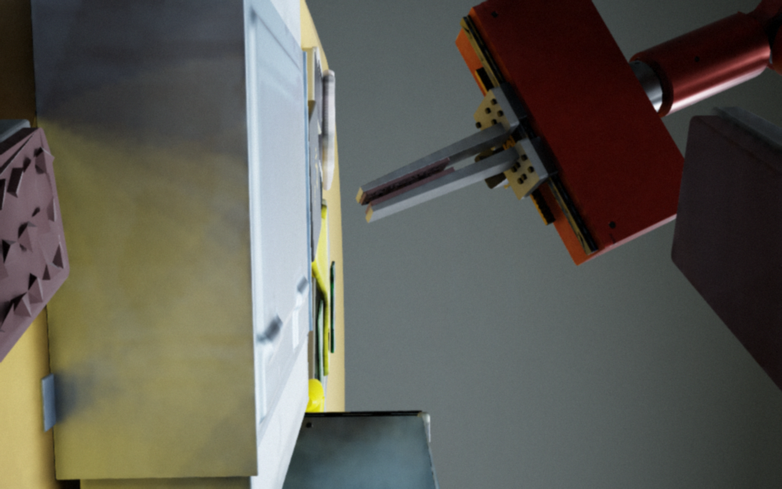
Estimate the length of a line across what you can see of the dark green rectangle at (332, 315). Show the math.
Real size ≈ 10.2 cm
Opposite edges: (332, 261), (333, 352)
Apparent size = sqrt((333 - 332)^2 + (352 - 261)^2) = 91 px
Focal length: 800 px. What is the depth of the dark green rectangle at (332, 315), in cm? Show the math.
Distance from the camera = focal length * real size / apparent size = 800 * 10.2 / 91 = 89.7 cm
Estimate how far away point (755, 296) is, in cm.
8.1
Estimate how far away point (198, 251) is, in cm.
17.8
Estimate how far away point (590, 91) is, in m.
0.47
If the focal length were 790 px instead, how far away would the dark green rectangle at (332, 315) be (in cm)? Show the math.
Distance from the camera = focal length * real size / apparent size = 790 * 10.2 / 91 = 88.5 cm
